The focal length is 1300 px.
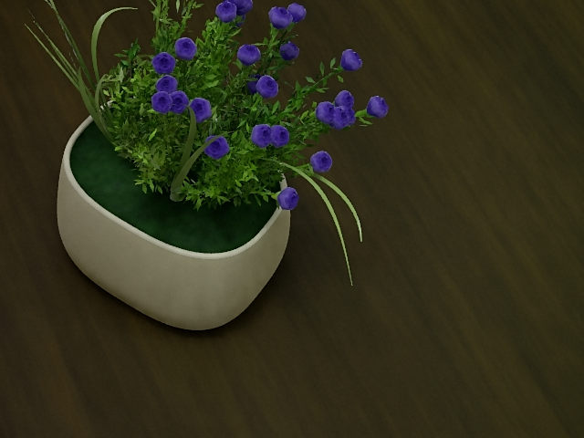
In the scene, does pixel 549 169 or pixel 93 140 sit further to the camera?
pixel 549 169

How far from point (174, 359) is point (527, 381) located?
175 millimetres

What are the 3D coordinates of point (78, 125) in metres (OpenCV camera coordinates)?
(-0.117, -0.051, 0.714)

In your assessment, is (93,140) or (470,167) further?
(470,167)

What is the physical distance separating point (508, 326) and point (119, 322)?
19.7cm

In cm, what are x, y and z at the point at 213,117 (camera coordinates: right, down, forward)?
(-3.4, -4.4, 56.1)

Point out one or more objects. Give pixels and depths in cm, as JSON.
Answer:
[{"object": "purple flowered plant", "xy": [205, 197], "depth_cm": 59.1}]

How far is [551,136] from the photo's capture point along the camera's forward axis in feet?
2.427

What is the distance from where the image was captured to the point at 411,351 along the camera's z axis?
652 millimetres

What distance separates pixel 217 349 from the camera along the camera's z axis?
25.30 inches

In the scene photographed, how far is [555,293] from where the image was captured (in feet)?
2.228

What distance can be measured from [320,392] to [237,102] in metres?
0.157

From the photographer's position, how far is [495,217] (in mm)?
704

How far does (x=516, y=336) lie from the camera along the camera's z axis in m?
0.662

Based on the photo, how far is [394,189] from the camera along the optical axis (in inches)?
27.89

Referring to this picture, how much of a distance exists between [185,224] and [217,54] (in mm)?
84

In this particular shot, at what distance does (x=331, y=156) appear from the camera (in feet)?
2.354

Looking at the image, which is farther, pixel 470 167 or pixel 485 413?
pixel 470 167
